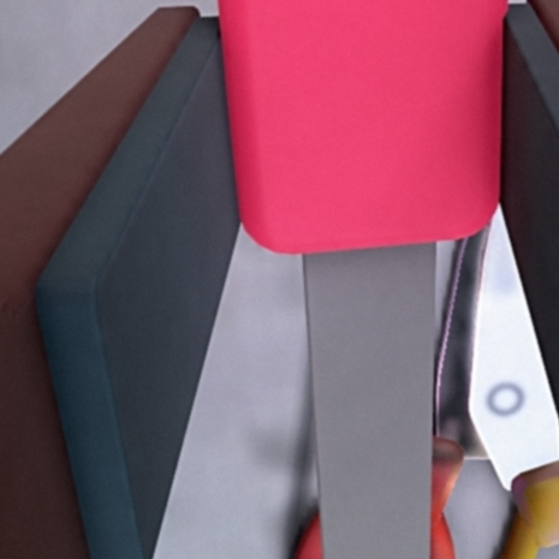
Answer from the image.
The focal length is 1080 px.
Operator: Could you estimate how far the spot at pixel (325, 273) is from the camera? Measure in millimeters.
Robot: 115
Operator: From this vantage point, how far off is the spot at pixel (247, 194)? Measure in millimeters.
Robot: 106
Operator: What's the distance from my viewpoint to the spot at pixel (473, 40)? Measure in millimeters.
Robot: 100
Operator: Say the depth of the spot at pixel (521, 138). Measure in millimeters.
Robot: 89
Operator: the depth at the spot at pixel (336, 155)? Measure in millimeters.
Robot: 104
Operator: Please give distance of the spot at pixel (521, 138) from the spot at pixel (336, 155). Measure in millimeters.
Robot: 21
